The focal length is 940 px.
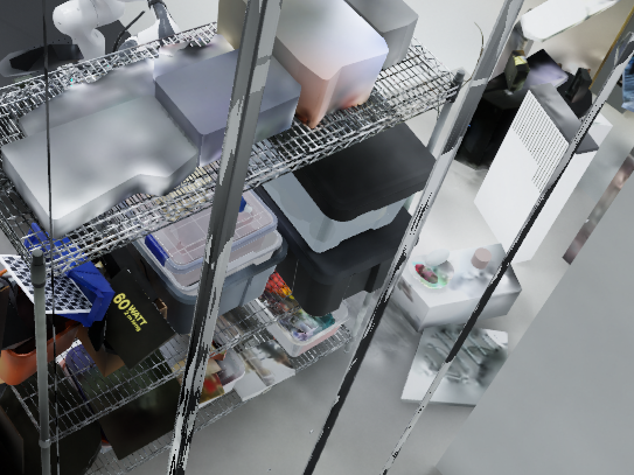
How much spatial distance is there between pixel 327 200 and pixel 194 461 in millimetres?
1307

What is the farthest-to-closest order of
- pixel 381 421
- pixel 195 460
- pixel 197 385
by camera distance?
pixel 381 421
pixel 195 460
pixel 197 385

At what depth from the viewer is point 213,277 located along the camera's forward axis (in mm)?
1235

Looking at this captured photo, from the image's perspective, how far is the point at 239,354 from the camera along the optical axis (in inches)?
140.18

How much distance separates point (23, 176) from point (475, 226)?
2.76m

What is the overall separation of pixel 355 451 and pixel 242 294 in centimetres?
94.5

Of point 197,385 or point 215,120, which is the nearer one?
point 197,385

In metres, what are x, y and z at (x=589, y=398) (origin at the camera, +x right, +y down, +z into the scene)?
(0.817, 0.484, 2.802)

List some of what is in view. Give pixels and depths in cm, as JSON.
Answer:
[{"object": "grey case", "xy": [155, 154], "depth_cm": 222.8}, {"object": "blue tray", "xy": [83, 273], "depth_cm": 261.5}, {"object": "flat black box", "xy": [124, 323], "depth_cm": 270.3}]

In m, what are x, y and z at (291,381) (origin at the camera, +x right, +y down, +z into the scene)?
(-0.102, 0.575, 3.763)

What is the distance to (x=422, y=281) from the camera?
3946 mm

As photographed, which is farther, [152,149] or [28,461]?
[28,461]

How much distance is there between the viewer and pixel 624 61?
66.22 inches

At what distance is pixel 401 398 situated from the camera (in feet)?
12.42

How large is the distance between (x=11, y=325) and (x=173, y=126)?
2.532ft

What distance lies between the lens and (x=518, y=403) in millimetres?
3077

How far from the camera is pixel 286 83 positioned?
239.7 centimetres

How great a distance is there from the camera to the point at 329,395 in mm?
3757
